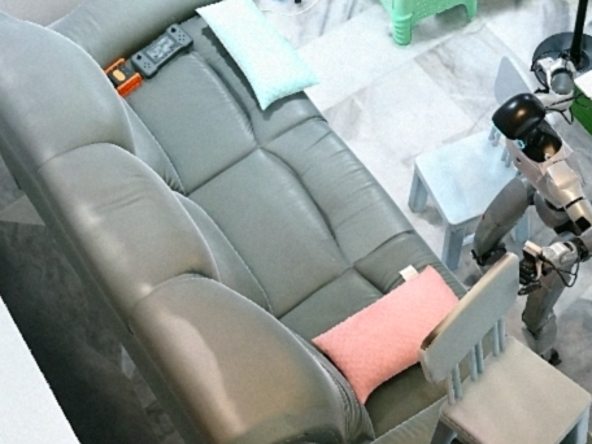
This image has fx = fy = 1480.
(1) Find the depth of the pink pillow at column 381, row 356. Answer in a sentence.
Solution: Relative to the camera, the pink pillow at column 381, row 356 sits at a depth of 4.34 m.
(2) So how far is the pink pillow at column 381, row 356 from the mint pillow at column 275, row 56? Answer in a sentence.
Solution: The direct distance between the pink pillow at column 381, row 356 and the mint pillow at column 275, row 56 works out to 1.18 m.
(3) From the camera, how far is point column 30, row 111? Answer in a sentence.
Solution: Along the camera's viewing axis, point column 30, row 111 is 4.34 m out.
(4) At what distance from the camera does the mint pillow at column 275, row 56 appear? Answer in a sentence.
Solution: Relative to the camera, the mint pillow at column 275, row 56 sits at a depth of 4.96 m.
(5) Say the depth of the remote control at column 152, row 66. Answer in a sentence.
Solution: The remote control at column 152, row 66 lies at roughly 5.05 m from the camera.
